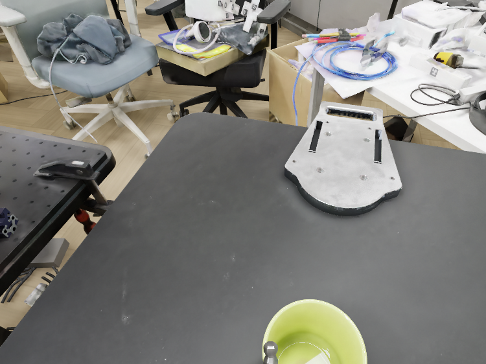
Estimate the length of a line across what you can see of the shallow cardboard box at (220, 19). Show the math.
Real size ~ 43.7 cm
Edges: (185, 3), (269, 43)
Apparent size = sqrt((269 - 185)**2 + (43 - 3)**2) = 93 px
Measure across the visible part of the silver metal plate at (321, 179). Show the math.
Real size ~ 20.0 cm
Edges: (284, 172), (390, 145)
Apparent size = sqrt((390 - 284)**2 + (172 - 145)**2) = 109 px
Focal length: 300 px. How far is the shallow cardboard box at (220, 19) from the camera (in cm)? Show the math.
Depth = focal length * real size / apparent size = 300 * 43.7 / 93 = 141.0 cm
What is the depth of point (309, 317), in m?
0.302
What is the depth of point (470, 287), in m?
0.380
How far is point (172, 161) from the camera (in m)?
0.544
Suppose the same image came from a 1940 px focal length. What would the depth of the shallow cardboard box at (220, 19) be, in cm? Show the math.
Depth = focal length * real size / apparent size = 1940 * 43.7 / 93 = 911.6 cm
